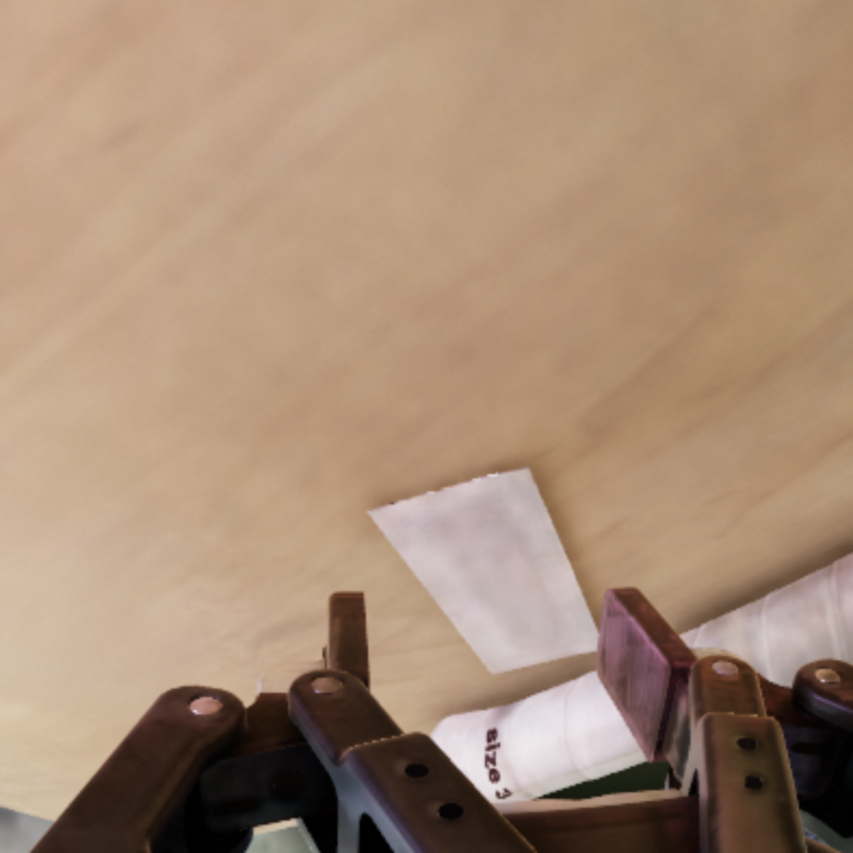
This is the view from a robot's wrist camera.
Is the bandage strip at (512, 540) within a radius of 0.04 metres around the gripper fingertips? yes
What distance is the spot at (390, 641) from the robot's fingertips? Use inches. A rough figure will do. 2 inches
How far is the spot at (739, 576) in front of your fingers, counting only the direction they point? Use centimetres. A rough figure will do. 3 centimetres
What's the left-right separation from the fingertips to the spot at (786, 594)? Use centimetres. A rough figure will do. right: 9 centimetres
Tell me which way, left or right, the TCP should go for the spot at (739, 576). right
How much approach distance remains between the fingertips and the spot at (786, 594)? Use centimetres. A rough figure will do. 2 centimetres
